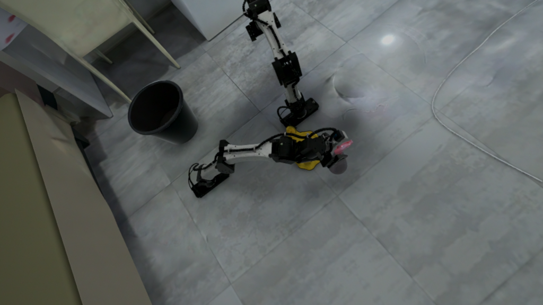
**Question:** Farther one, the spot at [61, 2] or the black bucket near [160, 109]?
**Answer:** The black bucket near [160, 109].

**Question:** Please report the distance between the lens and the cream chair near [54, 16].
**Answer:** About 1.24 m.

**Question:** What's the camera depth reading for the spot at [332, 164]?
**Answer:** About 1.00 m.

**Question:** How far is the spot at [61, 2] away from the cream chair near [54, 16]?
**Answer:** About 0.07 m.

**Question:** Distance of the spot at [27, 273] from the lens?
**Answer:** About 0.95 m.

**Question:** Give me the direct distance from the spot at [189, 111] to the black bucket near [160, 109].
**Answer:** About 0.21 m.

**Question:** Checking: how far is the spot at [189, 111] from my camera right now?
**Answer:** About 1.44 m.

